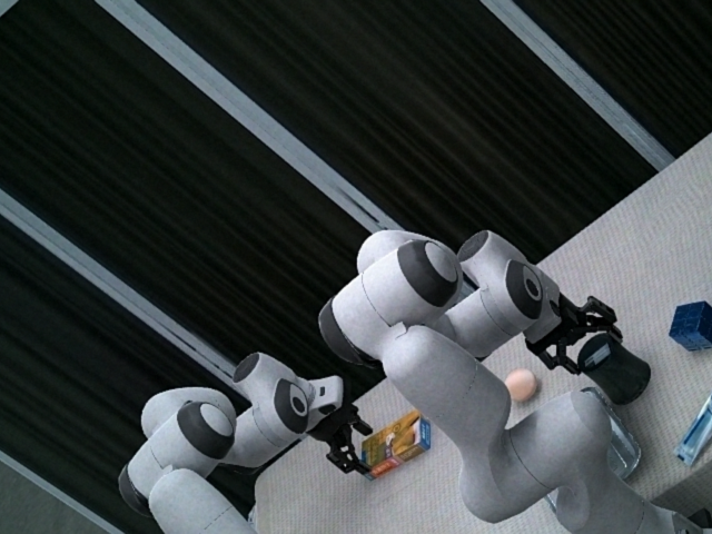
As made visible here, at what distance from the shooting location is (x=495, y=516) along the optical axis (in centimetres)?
292.9

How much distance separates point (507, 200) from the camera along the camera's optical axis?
4.138 m

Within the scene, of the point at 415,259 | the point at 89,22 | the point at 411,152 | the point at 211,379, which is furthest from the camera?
the point at 211,379

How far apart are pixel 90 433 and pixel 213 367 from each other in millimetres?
335

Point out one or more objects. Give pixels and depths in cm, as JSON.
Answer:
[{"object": "dark blue cube", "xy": [698, 318], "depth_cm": 330.6}, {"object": "black container", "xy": [600, 363], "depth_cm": 335.7}]

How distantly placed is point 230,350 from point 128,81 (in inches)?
28.67

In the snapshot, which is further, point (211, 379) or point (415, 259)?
point (211, 379)

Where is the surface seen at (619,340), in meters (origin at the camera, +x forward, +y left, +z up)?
(3.360, -0.443, -0.125)

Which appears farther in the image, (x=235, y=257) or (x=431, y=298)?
(x=235, y=257)

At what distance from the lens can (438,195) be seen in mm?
4103

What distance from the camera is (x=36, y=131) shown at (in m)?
3.941

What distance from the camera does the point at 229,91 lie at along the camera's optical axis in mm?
3886

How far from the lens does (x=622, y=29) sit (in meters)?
3.897

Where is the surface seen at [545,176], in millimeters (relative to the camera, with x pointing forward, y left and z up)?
(4122, -392, 187)

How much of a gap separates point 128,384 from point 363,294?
4.876 ft

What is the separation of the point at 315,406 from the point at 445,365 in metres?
0.909

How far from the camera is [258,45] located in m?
3.849

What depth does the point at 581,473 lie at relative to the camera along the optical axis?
288.5cm
